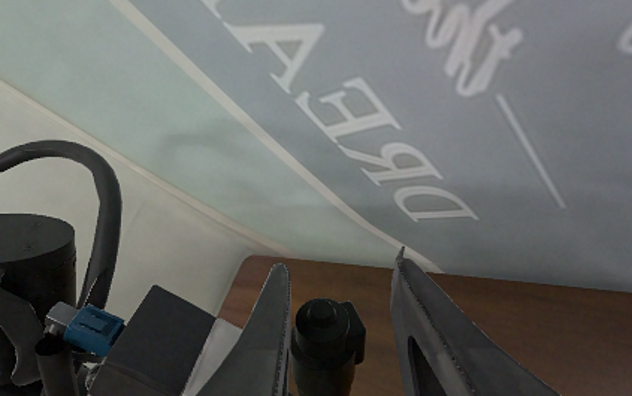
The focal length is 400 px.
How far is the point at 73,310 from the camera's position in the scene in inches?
5.07

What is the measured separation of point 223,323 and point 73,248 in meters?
0.10

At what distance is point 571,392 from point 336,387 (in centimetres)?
23.6

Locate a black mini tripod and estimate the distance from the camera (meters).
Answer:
(320,351), 0.102 meters

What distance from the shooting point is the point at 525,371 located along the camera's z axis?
0.06m

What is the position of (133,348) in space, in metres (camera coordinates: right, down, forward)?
(-0.053, 0.044, 0.114)

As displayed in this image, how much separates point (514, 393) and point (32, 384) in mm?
214

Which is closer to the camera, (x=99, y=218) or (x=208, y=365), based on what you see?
(x=208, y=365)

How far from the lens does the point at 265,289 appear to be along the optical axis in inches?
3.52

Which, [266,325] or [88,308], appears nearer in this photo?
[266,325]

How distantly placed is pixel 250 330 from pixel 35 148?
0.20m

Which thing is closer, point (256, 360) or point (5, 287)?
point (256, 360)

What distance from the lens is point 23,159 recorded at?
0.715ft

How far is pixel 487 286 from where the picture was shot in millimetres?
339

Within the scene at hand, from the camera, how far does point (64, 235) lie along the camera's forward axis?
0.597 ft

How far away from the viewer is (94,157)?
7.50 inches

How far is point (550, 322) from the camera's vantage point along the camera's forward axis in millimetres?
295

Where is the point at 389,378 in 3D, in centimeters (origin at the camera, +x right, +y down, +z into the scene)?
(6.4, 16.0, 35.3)
